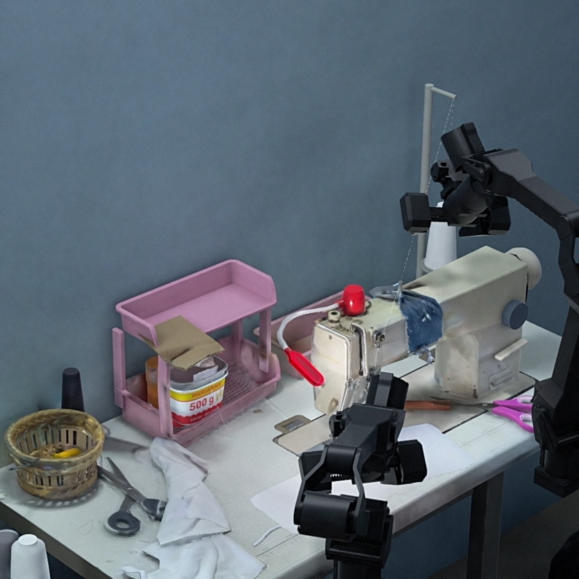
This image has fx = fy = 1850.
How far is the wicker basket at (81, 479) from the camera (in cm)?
286.5
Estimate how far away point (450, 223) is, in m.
3.011
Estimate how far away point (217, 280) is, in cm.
316.5
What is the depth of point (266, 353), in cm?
318.6
